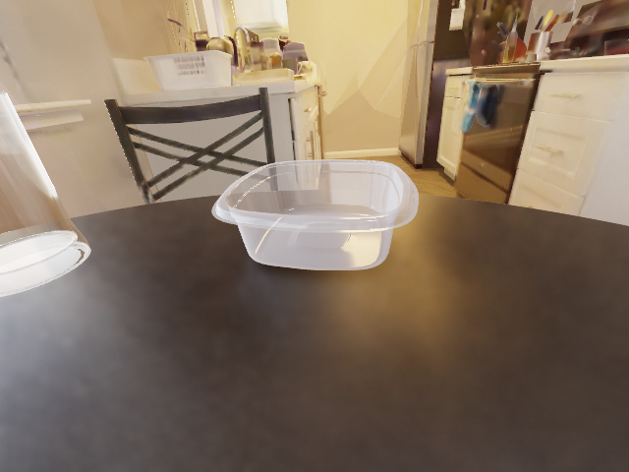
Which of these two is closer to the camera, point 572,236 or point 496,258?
point 496,258

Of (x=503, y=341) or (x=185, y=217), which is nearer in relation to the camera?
(x=503, y=341)

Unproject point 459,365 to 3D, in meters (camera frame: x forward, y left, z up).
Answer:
(0.157, -0.079, -0.070)

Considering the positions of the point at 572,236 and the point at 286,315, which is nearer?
the point at 286,315

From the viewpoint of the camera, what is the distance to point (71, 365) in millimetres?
176

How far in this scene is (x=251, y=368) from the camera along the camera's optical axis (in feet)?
0.54

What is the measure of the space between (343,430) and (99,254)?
29.9cm

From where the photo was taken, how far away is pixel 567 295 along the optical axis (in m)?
0.20

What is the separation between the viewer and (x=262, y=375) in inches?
6.33

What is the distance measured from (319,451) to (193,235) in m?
0.26

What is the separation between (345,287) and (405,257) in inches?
2.67

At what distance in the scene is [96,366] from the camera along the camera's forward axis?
174 millimetres

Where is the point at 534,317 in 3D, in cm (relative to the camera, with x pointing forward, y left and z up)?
(18.4, -13.9, -5.1)

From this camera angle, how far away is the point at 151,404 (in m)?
0.15

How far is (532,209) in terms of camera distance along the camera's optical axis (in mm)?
321

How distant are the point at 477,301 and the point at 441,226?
11.7cm

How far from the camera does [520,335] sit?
17.2cm

